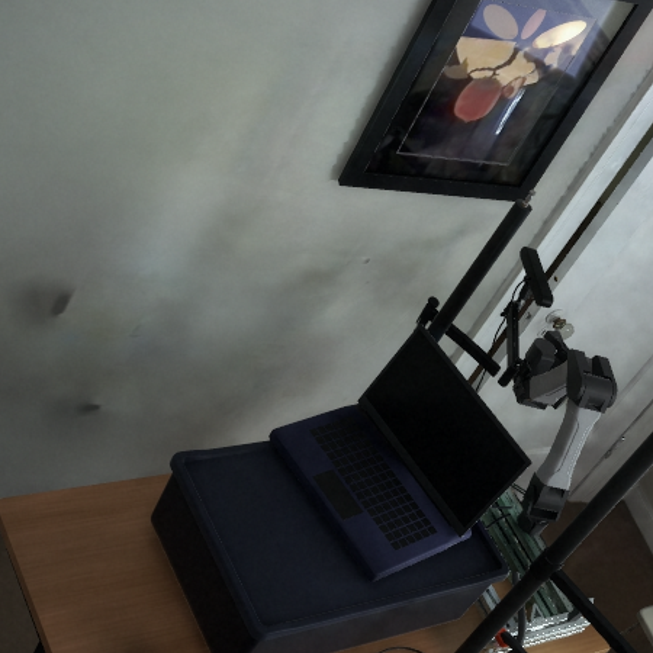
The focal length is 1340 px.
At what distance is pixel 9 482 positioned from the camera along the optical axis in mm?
3347

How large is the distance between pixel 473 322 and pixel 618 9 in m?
0.983

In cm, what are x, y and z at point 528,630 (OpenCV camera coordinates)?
(42.3, 63.6, 280.2)

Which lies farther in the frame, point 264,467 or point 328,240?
point 328,240

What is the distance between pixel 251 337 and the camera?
320.0 centimetres

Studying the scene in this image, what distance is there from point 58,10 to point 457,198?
107.3cm

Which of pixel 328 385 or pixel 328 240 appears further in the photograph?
pixel 328 385

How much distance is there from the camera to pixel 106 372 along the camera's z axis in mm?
3132

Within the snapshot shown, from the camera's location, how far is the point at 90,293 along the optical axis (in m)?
2.909

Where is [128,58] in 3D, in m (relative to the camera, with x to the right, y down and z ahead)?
(-0.362, -0.489, 2.456)

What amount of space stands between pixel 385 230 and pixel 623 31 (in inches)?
26.77

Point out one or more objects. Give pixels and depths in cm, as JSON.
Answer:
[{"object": "storage tub lid", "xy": [267, 541], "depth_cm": 244.2}, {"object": "laptop", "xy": [398, 466], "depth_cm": 266.9}]

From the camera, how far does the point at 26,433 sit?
3.215 meters

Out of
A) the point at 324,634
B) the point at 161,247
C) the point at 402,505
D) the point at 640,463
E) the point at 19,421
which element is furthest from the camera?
the point at 19,421

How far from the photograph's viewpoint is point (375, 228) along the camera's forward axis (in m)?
3.034

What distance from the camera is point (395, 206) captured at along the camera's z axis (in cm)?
299.8

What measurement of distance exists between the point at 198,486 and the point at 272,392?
0.948m

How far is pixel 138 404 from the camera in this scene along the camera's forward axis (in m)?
3.264
